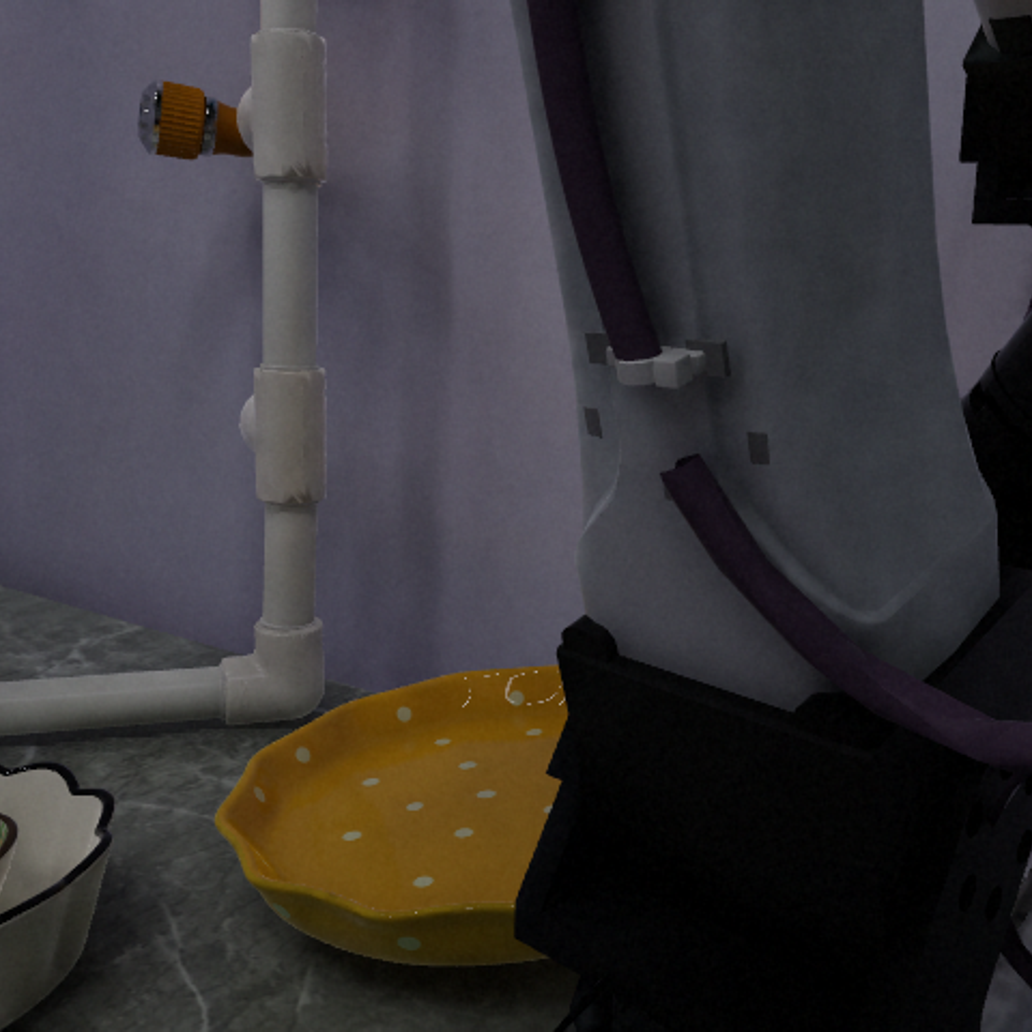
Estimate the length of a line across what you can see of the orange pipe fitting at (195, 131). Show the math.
True size ≈ 3.5 cm
Opposite edges: (191, 158), (202, 90)
Size in the image = √((202 - 191)² + (158 - 90)²) = 69 px
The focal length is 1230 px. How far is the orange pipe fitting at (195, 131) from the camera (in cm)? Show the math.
Depth = focal length × true size / size in the image = 1230 × 3.5 / 69 = 62.4 cm
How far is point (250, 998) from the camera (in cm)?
38.5
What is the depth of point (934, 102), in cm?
49.7
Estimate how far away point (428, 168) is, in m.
0.647
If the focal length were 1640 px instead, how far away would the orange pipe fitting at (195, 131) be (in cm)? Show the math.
Depth = focal length × true size / size in the image = 1640 × 3.5 / 69 = 83.2 cm
